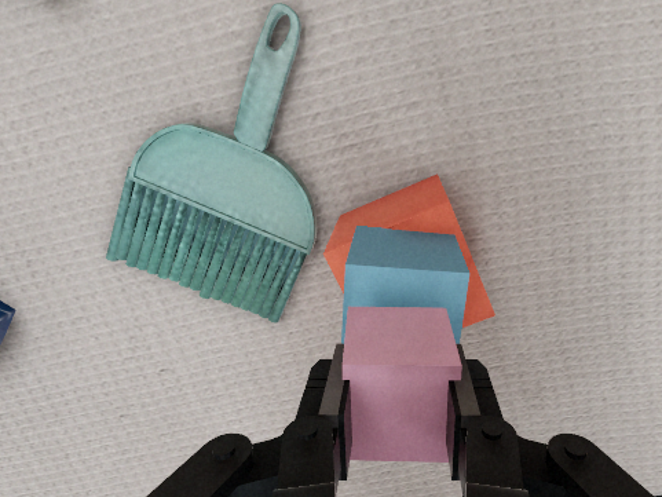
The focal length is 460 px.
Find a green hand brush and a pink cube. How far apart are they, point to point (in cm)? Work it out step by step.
Green hand brush: at (255, 231), depth ≈ 29.4 cm
Pink cube: at (403, 354), depth ≈ 13.5 cm
Difference in the image plane ≈ 10.1 cm
Depth difference = 29.4 − 13.5 = 15.9 cm
Total distance = √(difference in the image plane² + depth difference²) = √(10.1² + 15.9²) = 18.8 cm
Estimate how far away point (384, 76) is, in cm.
27.2
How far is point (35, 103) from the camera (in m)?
0.278
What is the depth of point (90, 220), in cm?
30.2
